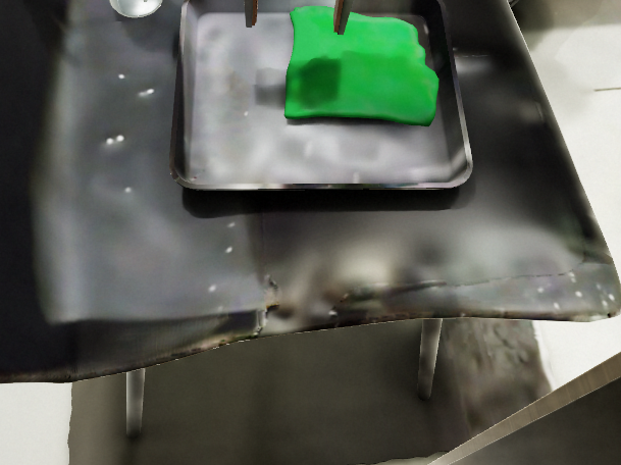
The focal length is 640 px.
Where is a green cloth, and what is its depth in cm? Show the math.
Pixel: (395, 60)
Edge pixels: (289, 61), (432, 69)
Size in pixels = √((432 − 289)² + (69 − 61)²) = 143 px
Physical size ≈ 11.4 cm
Distance from the camera = focal length × physical size ÷ size in pixels = 640 × 11.4 ÷ 143 = 51.0 cm
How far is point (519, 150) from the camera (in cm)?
49.5
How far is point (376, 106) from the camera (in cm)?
49.4
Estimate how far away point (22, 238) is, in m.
0.408
